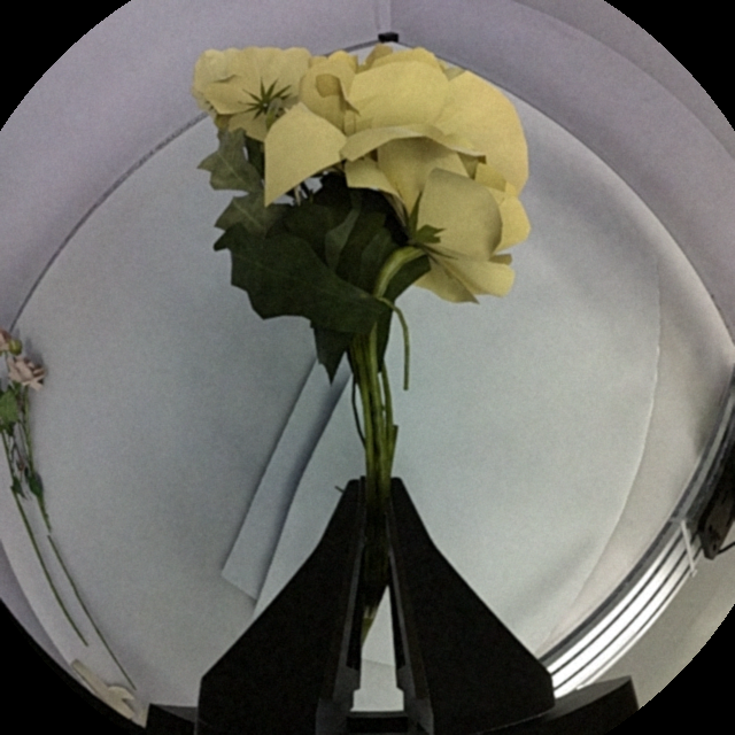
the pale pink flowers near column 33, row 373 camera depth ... 19.5 centimeters
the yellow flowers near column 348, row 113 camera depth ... 5.5 centimeters
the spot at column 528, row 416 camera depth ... 17.8 centimeters
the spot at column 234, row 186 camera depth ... 10.7 centimeters
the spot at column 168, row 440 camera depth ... 19.1 centimeters
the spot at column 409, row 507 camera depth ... 7.4 centimeters
